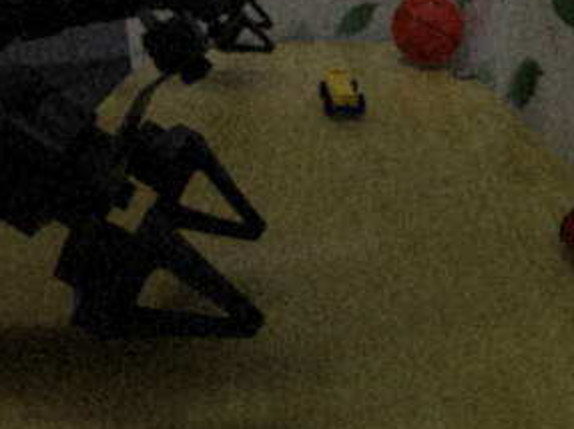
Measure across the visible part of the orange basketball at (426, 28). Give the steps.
Actual span ≈ 12.3 cm
Endpoints: (391, 28), (463, 28)
Apparent span = 463 - 391 = 72 px
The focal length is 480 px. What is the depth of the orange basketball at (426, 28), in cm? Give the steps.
Distance = focal length · actual span / apparent span = 480 · 12.3 / 72 = 82.0 cm
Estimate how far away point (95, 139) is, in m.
0.222
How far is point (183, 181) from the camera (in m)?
0.298
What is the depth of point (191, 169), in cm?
29.6
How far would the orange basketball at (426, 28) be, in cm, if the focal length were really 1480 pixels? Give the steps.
Distance = focal length · actual span / apparent span = 1480 · 12.3 / 72 = 252.8 cm
